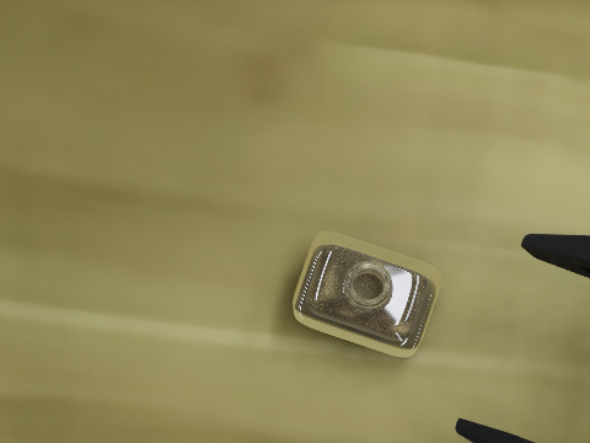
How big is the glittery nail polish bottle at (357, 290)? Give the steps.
Real size ≈ 3.5 cm
Edges: (301, 272), (430, 315)
Apparent size = √((430 - 301)² + (315 - 272)²) = 136 px
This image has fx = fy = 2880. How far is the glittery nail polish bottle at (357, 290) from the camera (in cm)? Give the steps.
Distance from the camera = focal length × real size / apparent size = 2880 × 3.5 / 136 = 74.1 cm
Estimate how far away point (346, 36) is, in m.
0.78
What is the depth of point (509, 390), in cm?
76.5
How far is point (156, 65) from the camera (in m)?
0.77
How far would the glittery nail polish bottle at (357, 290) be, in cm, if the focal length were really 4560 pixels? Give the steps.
Distance from the camera = focal length × real size / apparent size = 4560 × 3.5 / 136 = 117.4 cm
